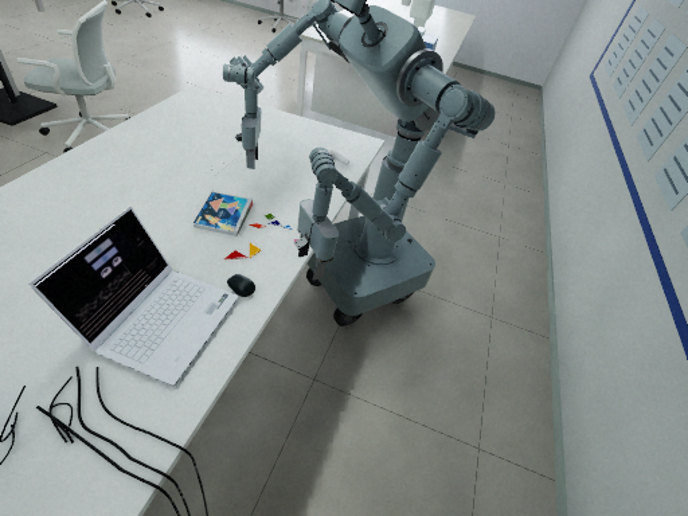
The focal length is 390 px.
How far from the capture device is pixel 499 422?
6.054 feet

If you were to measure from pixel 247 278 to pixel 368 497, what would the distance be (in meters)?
1.01

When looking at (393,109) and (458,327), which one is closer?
(393,109)

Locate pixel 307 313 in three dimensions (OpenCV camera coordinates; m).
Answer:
(-0.200, 0.302, 2.121)

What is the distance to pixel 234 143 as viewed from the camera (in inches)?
72.38

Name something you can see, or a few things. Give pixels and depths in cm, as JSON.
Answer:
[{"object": "black computer mouse", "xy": [242, 286], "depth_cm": 120.4}, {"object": "white laptop", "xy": [112, 312], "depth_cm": 104.1}]

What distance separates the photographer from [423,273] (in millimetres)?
1967

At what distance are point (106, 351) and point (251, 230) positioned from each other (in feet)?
2.01

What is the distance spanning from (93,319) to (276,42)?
3.762 ft

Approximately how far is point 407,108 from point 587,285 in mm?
1461

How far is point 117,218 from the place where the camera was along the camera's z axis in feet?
3.45

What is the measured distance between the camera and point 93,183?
1485mm

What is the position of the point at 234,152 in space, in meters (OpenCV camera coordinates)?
(-0.498, -0.480, 1.780)

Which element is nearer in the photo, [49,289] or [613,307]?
[49,289]

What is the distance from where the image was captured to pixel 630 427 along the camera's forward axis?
1.39 metres

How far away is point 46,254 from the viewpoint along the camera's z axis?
3.989 feet

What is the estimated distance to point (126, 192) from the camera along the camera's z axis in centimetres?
147.6
